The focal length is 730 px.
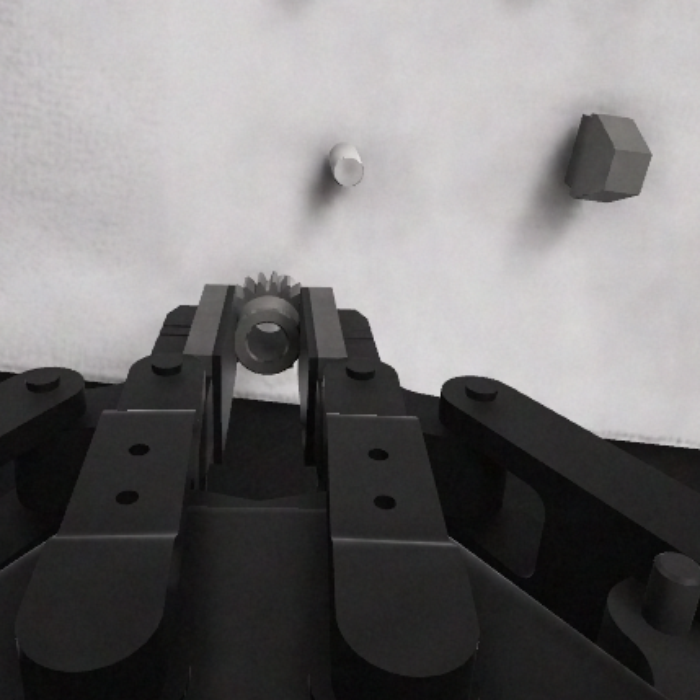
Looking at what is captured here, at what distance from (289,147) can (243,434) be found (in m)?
0.095

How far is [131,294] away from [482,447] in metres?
0.129

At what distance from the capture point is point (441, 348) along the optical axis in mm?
218

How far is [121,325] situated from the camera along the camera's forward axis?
0.679 feet

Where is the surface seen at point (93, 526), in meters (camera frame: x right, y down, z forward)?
(-0.026, 0.018, 0.074)

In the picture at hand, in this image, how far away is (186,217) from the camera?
19.4cm

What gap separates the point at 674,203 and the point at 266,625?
176 mm

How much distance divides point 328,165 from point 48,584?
0.147 meters

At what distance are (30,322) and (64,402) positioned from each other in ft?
0.372

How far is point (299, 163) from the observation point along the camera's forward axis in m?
0.190

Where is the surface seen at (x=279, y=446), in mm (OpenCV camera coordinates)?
(-23, 31, 237)

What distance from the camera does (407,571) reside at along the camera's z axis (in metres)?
0.068

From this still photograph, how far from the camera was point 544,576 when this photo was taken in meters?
0.104

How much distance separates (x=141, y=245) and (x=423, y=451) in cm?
13.2

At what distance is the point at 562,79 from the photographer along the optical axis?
0.186m

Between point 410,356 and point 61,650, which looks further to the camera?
point 410,356

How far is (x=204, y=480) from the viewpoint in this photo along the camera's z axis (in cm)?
12.2

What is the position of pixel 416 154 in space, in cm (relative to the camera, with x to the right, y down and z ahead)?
(1.8, -5.2, 19.1)

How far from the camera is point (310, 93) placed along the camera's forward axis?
18.2cm
